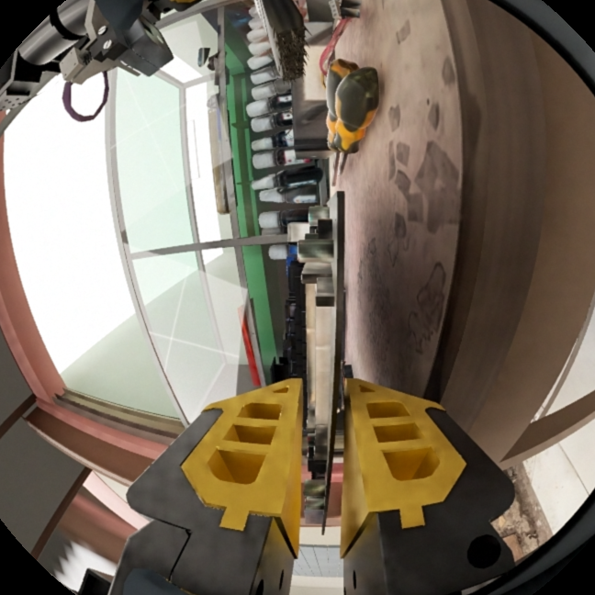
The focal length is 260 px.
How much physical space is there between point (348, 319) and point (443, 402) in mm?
247

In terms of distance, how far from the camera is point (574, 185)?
79mm

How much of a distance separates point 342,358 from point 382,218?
9.80 inches

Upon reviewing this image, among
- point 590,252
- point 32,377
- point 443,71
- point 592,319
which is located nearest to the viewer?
point 443,71

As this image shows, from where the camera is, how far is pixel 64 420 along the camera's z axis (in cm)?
93.9

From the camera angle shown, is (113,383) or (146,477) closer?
(146,477)

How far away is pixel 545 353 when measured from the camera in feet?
0.425

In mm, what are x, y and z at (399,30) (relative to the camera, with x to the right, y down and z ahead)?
(53, -141, 77)

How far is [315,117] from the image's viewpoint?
10.96 inches

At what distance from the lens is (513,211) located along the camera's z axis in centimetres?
6.2

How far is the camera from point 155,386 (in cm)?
119.1

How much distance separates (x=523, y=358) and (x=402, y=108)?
7.02 inches

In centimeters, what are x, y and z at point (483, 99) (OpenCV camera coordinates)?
(5.6, -6.0, 4.8)

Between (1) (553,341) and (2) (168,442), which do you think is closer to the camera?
(1) (553,341)

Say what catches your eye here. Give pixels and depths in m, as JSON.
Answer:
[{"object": "yellow handled screwdriver", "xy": [357, 109], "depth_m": 0.138}, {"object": "black handled cleaning brush", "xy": [287, 29], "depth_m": 0.069}, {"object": "red cable", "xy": [345, 6], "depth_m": 0.093}]

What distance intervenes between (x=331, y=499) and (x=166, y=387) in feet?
2.238

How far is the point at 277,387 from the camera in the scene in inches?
3.12

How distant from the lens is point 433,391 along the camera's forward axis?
10.3 cm
